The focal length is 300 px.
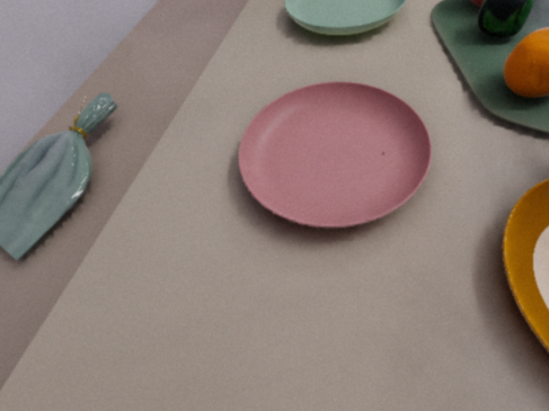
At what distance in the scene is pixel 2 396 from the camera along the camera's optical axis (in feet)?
0.830

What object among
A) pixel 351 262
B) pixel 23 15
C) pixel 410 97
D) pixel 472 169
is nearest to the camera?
pixel 351 262

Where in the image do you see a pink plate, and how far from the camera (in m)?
(347, 181), 0.284 m

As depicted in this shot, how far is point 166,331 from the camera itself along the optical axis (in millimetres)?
251

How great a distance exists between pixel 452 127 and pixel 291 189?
189mm

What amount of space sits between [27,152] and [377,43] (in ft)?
1.483

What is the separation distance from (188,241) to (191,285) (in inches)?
1.71

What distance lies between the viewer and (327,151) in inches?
12.16

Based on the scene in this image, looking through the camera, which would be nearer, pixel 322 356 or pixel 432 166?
pixel 322 356

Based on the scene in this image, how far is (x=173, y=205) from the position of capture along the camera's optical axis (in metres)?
0.318

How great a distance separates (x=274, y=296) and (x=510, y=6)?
417 mm

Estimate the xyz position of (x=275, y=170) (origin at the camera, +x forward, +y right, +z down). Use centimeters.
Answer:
(30.9, 0.3, -3.7)

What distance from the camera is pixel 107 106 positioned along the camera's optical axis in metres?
0.379

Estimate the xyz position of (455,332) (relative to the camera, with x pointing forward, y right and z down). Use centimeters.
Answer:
(20.4, 13.3, 9.3)

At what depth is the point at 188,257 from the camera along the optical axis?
0.927ft

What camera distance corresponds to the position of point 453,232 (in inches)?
9.49

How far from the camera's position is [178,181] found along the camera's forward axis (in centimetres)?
33.4

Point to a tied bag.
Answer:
(34, 200)

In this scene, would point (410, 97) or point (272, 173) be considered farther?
point (410, 97)
